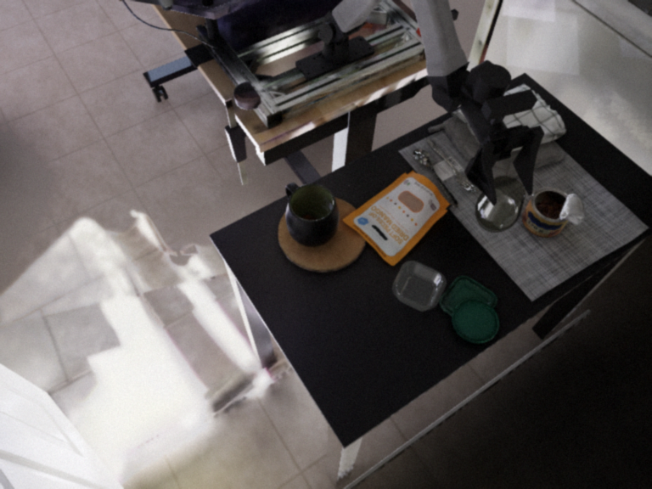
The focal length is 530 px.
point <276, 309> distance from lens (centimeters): 100.8
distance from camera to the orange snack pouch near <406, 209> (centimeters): 108.5
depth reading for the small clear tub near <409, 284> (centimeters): 103.4
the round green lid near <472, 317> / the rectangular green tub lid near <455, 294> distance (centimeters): 5.7
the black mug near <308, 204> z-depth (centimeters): 107.6
